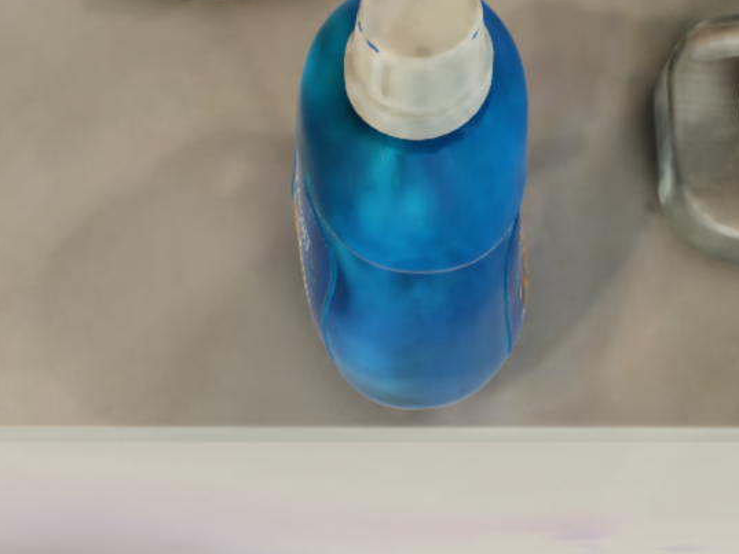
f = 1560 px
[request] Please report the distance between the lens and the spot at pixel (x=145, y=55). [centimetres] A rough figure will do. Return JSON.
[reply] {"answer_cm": 38}
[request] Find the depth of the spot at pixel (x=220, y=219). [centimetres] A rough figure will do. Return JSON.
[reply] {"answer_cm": 37}
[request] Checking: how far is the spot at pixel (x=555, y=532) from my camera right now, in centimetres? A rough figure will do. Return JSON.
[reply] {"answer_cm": 46}
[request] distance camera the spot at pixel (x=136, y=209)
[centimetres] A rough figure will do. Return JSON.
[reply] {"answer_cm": 37}
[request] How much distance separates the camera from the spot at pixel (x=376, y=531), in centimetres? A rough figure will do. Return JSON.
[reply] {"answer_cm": 46}
